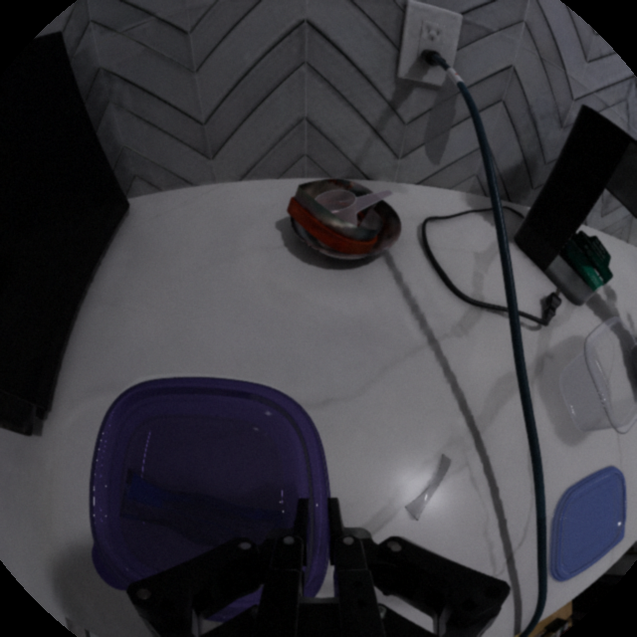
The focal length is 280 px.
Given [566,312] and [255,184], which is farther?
[255,184]

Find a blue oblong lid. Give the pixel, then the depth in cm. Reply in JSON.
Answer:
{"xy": [567, 503], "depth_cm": 14.7}

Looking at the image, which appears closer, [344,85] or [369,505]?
[369,505]

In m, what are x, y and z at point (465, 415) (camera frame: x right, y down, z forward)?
(0.133, 0.088, 0.215)

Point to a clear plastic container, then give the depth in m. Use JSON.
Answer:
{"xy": [613, 368], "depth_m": 0.212}

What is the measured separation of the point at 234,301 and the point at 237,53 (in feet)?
1.072

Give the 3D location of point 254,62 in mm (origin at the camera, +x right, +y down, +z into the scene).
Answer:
(-83, -332, 240)

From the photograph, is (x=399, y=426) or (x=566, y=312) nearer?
(x=399, y=426)

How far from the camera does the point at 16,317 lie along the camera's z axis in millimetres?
152

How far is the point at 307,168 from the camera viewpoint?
0.393 m

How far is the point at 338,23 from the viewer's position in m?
0.197

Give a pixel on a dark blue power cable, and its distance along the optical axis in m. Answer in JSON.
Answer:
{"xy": [438, 121], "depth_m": 0.260}

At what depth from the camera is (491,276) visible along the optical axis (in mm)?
307

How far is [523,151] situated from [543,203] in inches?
5.78

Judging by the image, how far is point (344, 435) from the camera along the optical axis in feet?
0.682

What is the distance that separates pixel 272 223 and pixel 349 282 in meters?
0.137

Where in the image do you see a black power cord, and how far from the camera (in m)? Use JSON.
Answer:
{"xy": [459, 295], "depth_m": 0.282}

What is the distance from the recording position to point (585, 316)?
28.0 cm

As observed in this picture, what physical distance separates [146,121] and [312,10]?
0.283m

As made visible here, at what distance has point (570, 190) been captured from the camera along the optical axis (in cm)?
22.4

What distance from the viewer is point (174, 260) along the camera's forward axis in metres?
0.307
